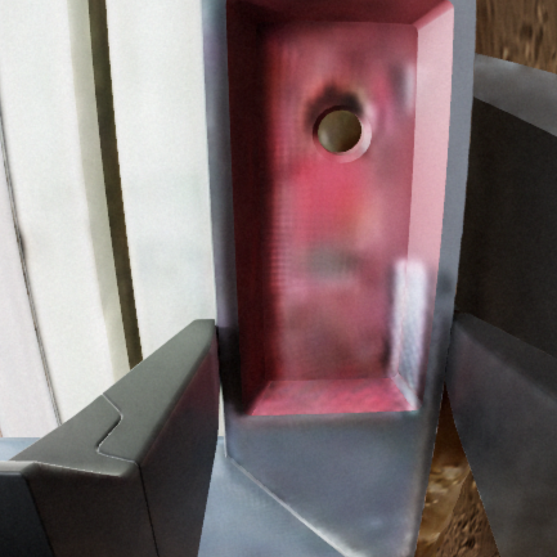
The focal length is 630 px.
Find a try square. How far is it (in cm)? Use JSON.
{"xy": [322, 448], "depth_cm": 11.9}
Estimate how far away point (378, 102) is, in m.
0.092
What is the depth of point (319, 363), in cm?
11.5
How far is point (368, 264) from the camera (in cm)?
10.5
